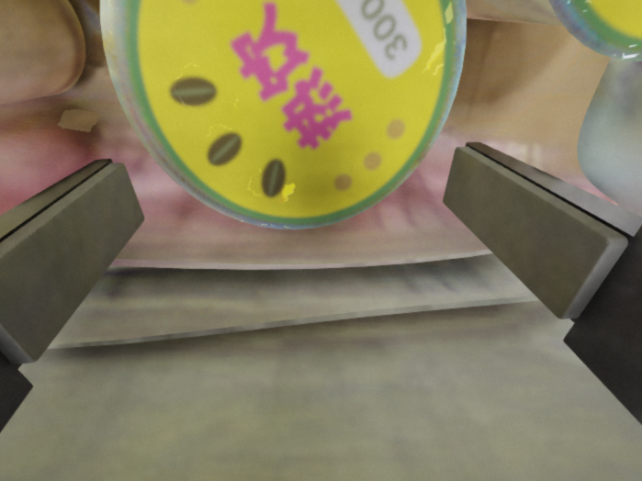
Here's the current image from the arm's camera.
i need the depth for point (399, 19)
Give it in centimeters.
roughly 7.4 cm

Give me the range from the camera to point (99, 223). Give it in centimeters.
roughly 6.6 cm

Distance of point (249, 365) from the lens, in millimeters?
roughly 96 mm

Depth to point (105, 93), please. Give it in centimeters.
roughly 16.2 cm

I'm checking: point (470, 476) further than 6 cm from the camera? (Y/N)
Y

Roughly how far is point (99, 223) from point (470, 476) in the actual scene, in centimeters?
roughly 10.8 cm

